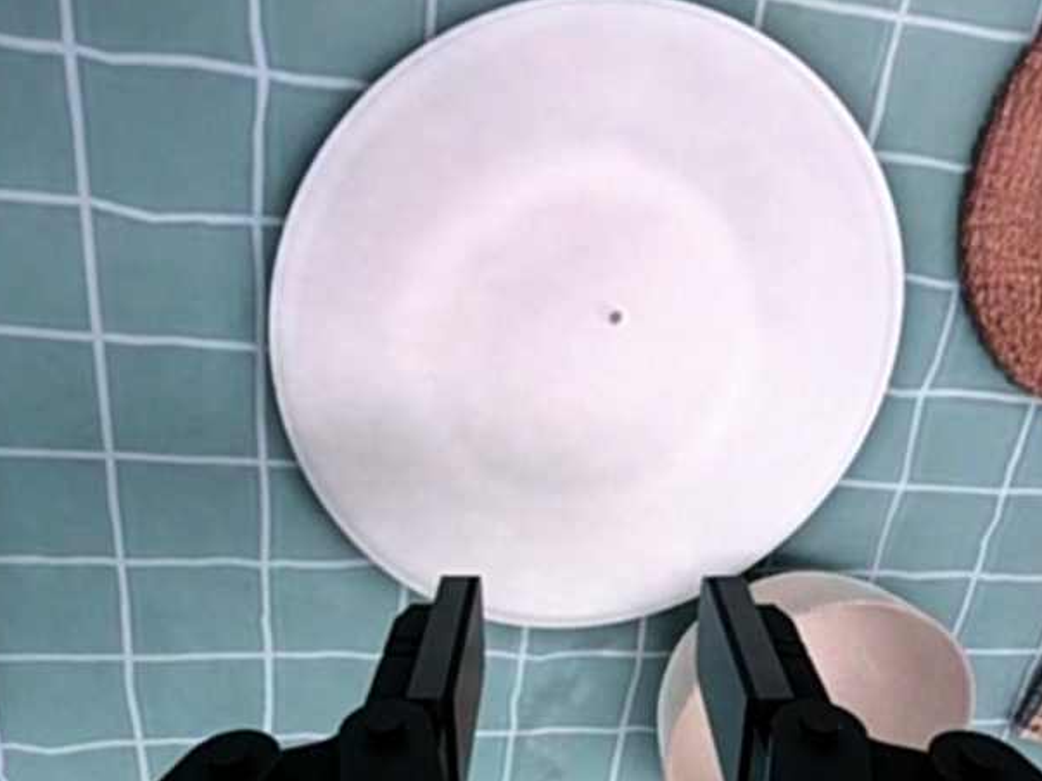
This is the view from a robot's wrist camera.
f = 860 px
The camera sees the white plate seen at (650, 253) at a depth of 11.0 inches.
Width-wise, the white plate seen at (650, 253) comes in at 8.0 inches.
